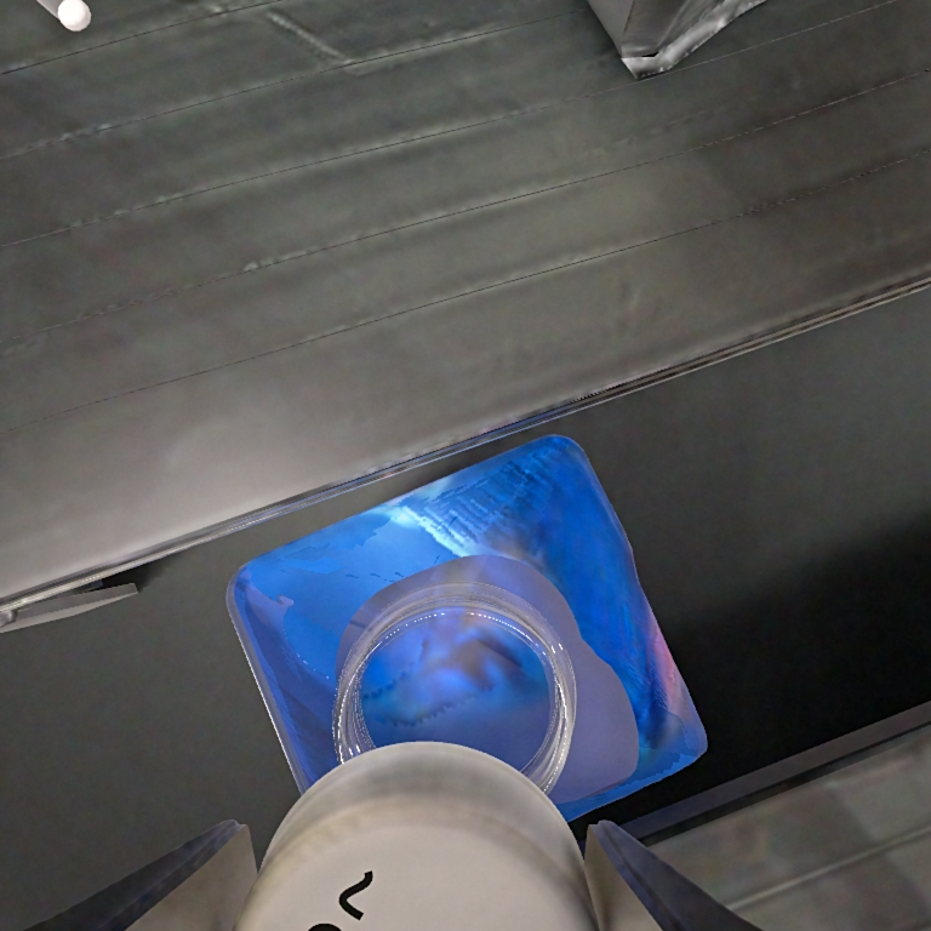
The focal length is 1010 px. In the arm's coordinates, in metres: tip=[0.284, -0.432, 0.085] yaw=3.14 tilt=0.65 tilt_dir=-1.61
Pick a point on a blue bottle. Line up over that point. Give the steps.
Blue bottle: pixel (473, 616)
Going straight down, the gripper lands at: (421, 719)
Gap right in the image ≈ 0.009 m
Gap up in the image ≈ 0.024 m
Image right, in the arm's axes = (cos(yaw), sin(yaw)) = (cos(3.14), sin(3.14)) = (-1.000, 0.002)
Image up, in the arm's axes = (-sin(yaw), cos(yaw)) = (-0.002, -1.000)
Move = gap right × image right + gap up × image up = 0.009 × (-1.000, 0.002) + 0.024 × (-0.002, -1.000) = (-0.009, -0.024) m
Target = tip + move = (0.284, -0.432) + (-0.009, -0.024) = (0.275, -0.456) m
Length of the move = √((-0.009)² + (-0.024)²) = 0.026 m
Lined up to begin with (within 0.02 m)? 0.026 ≥ 0.02, so no
